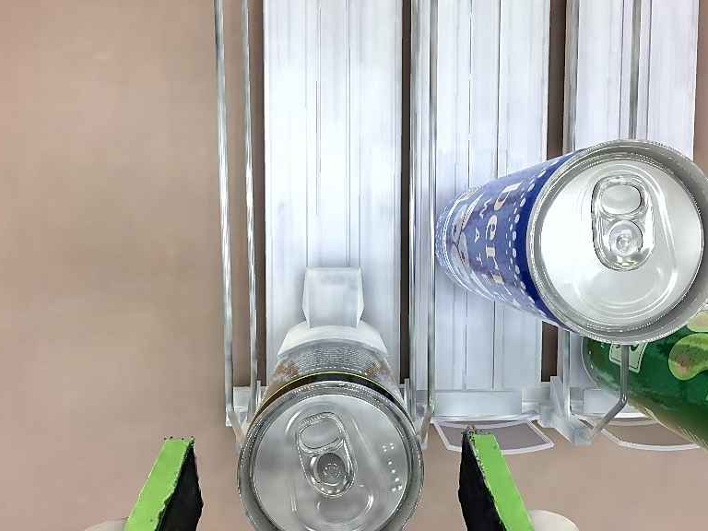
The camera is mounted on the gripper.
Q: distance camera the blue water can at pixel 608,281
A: 13.9 cm
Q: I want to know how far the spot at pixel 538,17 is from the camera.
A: 26.3 cm
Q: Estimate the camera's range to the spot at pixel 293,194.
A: 26.4 cm
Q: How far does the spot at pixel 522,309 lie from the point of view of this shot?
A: 16.9 cm
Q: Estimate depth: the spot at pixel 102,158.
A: 27.0 cm
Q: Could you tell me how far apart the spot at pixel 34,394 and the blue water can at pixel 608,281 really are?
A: 26.6 cm
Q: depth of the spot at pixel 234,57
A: 26.9 cm
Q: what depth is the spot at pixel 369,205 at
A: 26.5 cm
